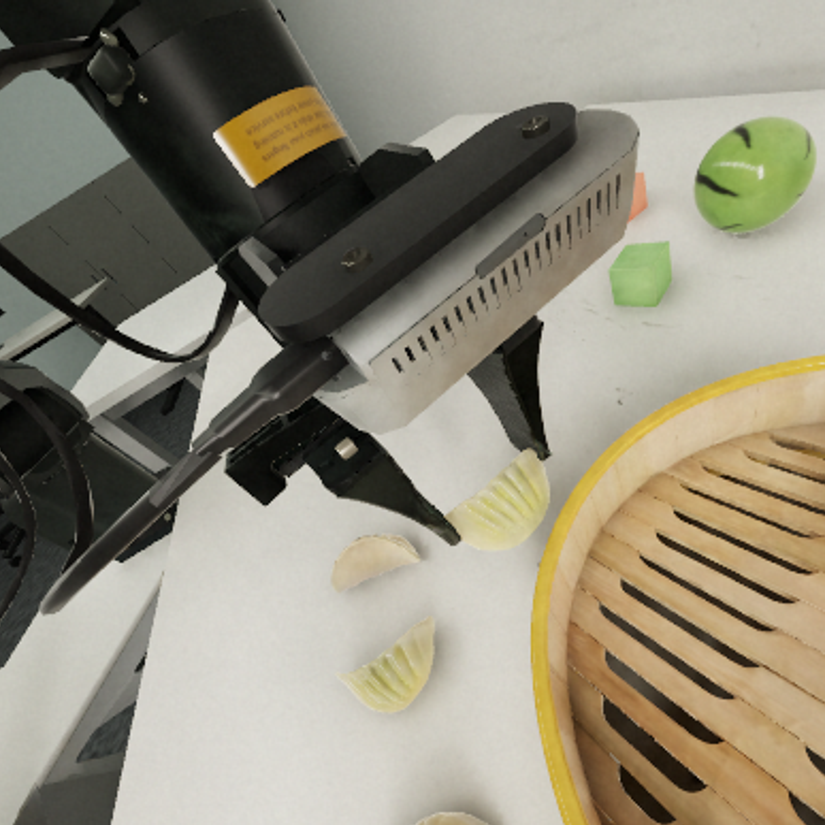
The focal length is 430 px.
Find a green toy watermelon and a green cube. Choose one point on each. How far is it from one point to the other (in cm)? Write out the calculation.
Green toy watermelon: at (740, 192), depth ≈ 30.2 cm
Green cube: at (634, 286), depth ≈ 32.6 cm
Gap in the image plane ≈ 8.8 cm
Depth gap = 32.6 - 30.2 = 2.4 cm
Straight-line distance = sqrt(gap in the image plane^2 + depth gap^2) = sqrt(8.8^2 + 2.4^2) = 9.1 cm
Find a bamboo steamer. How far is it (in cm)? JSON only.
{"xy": [615, 514], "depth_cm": 20.2}
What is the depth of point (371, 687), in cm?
20.0
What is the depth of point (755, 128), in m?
0.29
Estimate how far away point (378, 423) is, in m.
0.09
